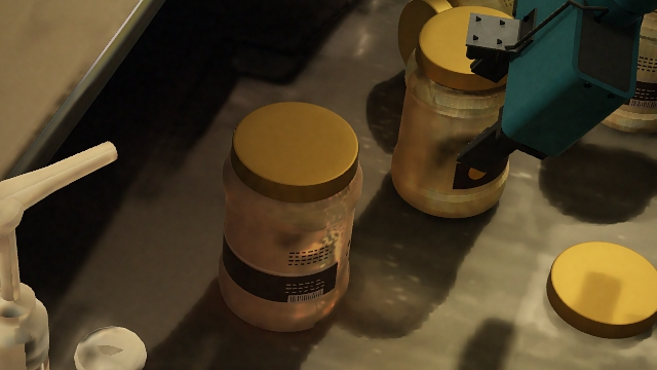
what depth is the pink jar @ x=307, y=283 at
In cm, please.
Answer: About 118.5 centimeters
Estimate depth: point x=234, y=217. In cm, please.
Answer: About 116.6 centimeters
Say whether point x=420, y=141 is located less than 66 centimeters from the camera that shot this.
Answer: Nope
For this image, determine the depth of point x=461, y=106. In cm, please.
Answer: About 123.6 centimeters
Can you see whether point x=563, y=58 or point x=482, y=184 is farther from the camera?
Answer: Point x=482, y=184
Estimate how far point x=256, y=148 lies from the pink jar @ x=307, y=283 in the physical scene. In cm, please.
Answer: About 11.3 centimeters
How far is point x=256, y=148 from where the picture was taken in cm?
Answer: About 114.2 centimeters
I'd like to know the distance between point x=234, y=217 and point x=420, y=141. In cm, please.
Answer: About 19.1 centimeters
